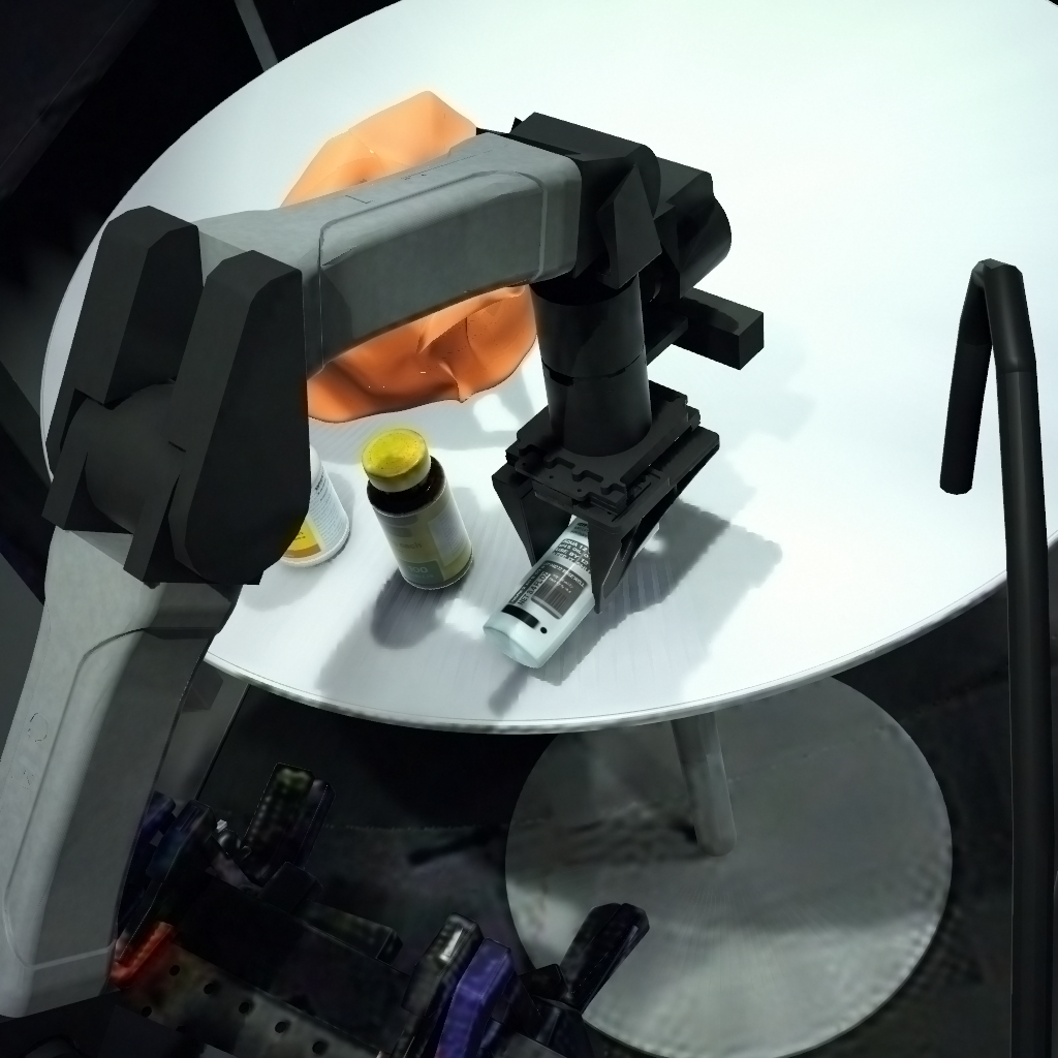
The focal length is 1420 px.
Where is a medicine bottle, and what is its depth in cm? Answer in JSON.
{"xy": [433, 524], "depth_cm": 87.2}
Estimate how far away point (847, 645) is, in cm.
82.8
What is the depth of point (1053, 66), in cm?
113.7
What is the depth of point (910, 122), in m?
1.128
